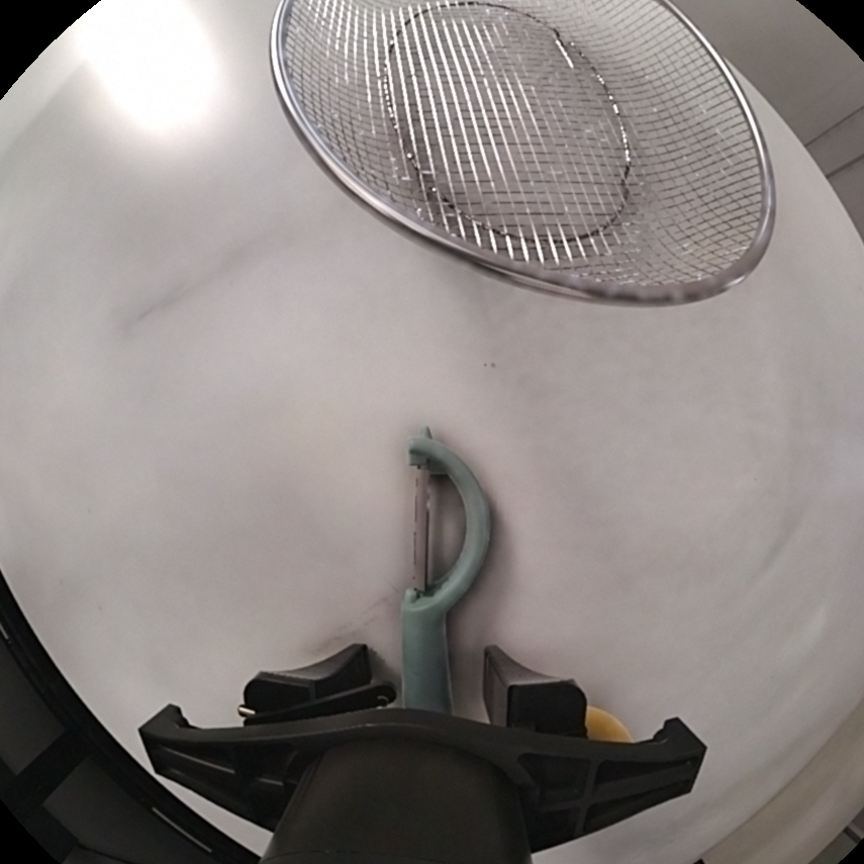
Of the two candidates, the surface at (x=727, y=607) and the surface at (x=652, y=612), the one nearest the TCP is the surface at (x=652, y=612).
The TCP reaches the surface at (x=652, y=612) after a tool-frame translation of 11.5 cm right, 1.6 cm up and 0.9 cm forward.
